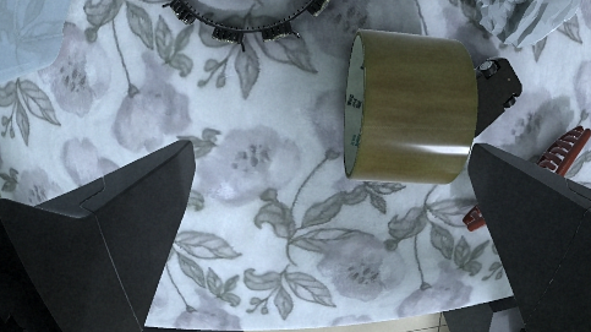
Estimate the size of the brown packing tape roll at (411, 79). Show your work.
Physical span: about 7.8 cm
Edges: (407, 183), (414, 34)
Span in the image = sqrt((414 - 407)^2 + (183 - 34)^2) = 149 px
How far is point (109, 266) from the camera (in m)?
0.066
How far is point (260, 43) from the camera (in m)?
0.246
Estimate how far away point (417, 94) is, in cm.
16.6
